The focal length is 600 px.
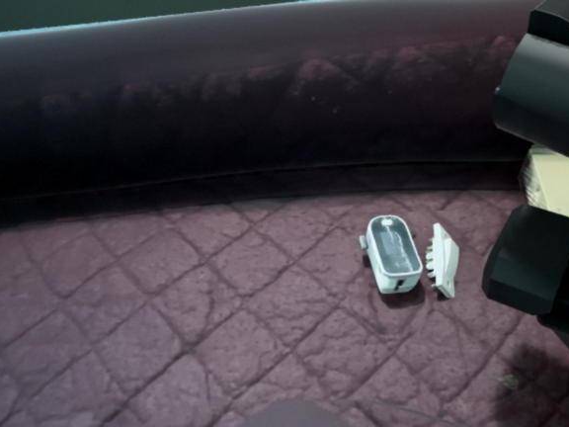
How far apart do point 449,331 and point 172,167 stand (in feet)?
0.848

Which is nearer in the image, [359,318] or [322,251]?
[359,318]

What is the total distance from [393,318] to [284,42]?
0.233m

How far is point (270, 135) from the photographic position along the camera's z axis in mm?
483

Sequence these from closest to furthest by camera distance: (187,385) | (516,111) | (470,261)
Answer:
(516,111), (187,385), (470,261)

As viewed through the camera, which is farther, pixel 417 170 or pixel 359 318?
pixel 417 170

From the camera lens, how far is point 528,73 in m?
0.255

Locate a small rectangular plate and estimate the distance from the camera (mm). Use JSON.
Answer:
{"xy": [441, 247], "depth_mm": 452}

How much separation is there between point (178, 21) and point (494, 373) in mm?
386

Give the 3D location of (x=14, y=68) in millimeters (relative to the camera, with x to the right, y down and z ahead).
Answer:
(-219, -117, 495)

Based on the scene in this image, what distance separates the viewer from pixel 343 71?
46.6 cm

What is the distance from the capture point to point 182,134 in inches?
18.92

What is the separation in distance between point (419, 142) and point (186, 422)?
0.913ft

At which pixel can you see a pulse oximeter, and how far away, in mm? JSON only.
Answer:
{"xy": [392, 251], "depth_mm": 436}

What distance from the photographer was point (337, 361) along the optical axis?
0.415 m

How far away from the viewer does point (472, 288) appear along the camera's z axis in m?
0.445

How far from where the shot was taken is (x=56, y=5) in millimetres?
1521

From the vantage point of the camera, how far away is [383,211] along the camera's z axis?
0.498m

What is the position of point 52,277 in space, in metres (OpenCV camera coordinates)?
(-0.184, 0.051, 0.484)
